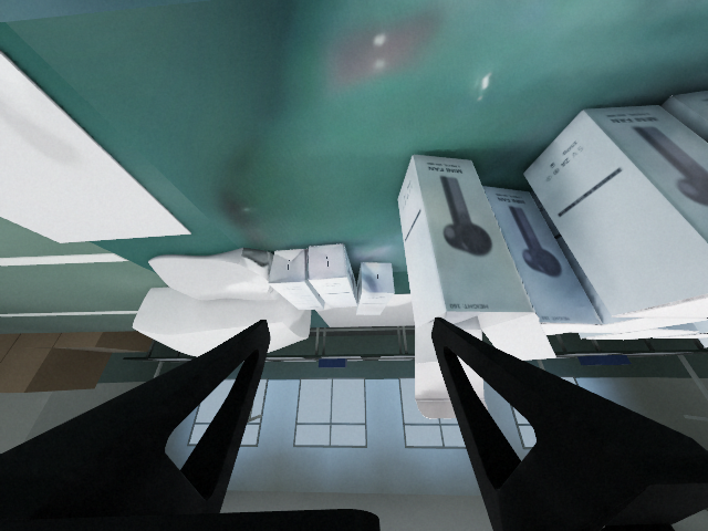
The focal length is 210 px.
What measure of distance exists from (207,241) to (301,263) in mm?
177

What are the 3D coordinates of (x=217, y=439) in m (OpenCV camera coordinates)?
(-0.052, 0.066, 0.079)

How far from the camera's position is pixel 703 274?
125mm

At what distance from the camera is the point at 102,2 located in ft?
0.448

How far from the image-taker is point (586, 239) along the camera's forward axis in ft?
0.616

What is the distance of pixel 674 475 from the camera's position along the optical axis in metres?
0.035

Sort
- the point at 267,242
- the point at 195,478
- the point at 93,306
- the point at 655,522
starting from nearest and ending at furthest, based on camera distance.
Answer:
the point at 655,522 < the point at 195,478 < the point at 267,242 < the point at 93,306

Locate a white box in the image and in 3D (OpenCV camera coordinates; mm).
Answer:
(658, 248), at (211, -12, 143)

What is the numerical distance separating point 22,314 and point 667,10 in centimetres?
171.0

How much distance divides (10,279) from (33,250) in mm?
279

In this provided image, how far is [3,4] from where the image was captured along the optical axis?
0.450 ft

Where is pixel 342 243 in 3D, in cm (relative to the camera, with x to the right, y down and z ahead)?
(-2.2, -4.1, 39.3)

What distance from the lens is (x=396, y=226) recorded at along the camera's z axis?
34.7 cm

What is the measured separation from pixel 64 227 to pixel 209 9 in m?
0.438

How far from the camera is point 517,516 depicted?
0.061m

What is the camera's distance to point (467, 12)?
5.57 inches

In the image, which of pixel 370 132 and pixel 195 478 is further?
pixel 370 132

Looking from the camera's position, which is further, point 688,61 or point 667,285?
point 688,61
